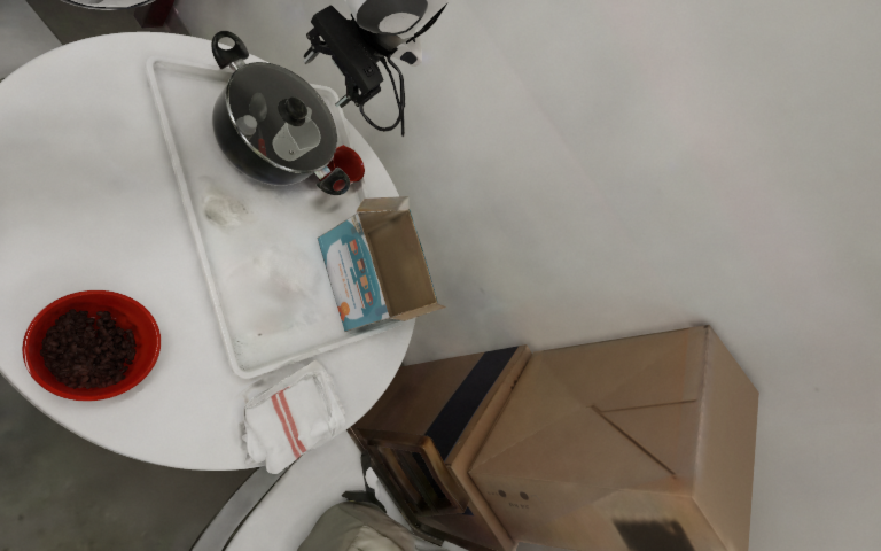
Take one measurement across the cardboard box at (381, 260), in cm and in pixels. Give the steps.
Actual size ≈ 22.7 cm
Edge pixels: (329, 278), (422, 247)
Size in pixels = √((422 - 329)² + (278 - 247)²) = 98 px
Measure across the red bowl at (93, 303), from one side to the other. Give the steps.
Actual size ≈ 16.1 cm
Edge pixels: (91, 290), (91, 400)
Size in pixels = 400 - 290 = 110 px
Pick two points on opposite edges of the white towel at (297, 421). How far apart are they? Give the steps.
Actual size ≈ 14.7 cm
Edge pixels: (275, 384), (312, 446)
Size in pixels = √((312 - 275)² + (446 - 384)²) = 72 px
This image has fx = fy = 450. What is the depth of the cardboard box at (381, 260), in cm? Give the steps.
Distance from the camera = focal length · actual size / size in pixels = 450 · 22.7 / 98 = 104.2 cm
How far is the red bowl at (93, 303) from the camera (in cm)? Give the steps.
Distance from the camera = focal length · actual size / size in pixels = 450 · 16.1 / 110 = 65.9 cm
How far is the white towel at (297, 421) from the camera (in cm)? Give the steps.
Distance from the camera = focal length · actual size / size in pixels = 450 · 14.7 / 72 = 91.9 cm
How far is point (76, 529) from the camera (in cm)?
118.3
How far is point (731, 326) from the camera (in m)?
1.184
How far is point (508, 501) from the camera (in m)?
1.151
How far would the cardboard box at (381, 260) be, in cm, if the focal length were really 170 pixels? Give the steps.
Distance from the camera = focal length · actual size / size in pixels = 170 · 22.7 / 98 = 39.4 cm
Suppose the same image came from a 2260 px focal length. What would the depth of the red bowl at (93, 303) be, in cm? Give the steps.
Distance from the camera = focal length · actual size / size in pixels = 2260 · 16.1 / 110 = 330.8 cm
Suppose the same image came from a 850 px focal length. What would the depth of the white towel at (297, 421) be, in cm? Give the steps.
Distance from the camera = focal length · actual size / size in pixels = 850 · 14.7 / 72 = 173.5 cm
